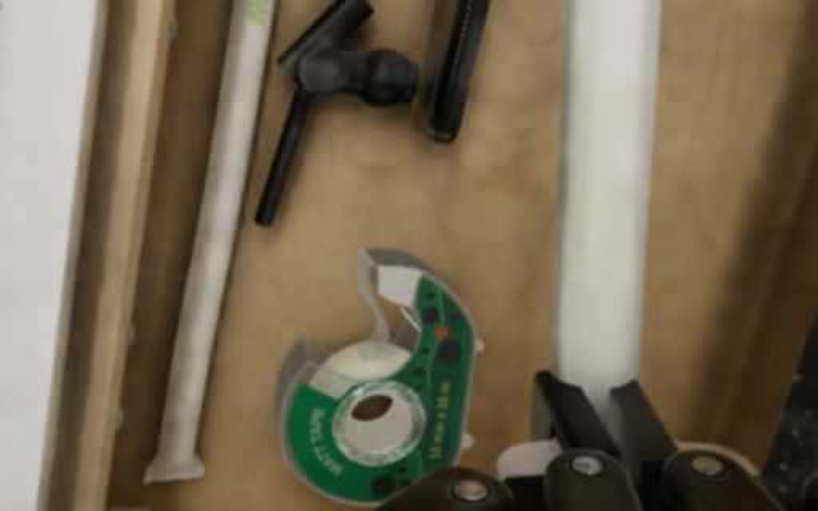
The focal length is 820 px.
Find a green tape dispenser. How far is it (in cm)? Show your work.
Location: (389, 459)
Opposite edges: (316, 490), (453, 292)
Size in the image = √((453 - 316)² + (490 - 292)²) = 241 px
True size ≈ 9.1 cm
Distance from the camera = focal length × true size / size in the image = 820 × 9.1 / 241 = 31.0 cm
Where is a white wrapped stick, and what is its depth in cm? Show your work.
Location: (623, 125)
Opposite edges: (556, 211), (648, 214)
Size in the image = √((648 - 556)² + (214 - 211)²) = 92 px
True size ≈ 1.7 cm
Distance from the camera = focal length × true size / size in the image = 820 × 1.7 / 92 = 15.2 cm
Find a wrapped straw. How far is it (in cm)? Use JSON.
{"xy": [251, 18], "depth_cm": 27.0}
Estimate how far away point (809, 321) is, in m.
0.37
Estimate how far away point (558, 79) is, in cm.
31.3
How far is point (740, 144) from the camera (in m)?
0.34
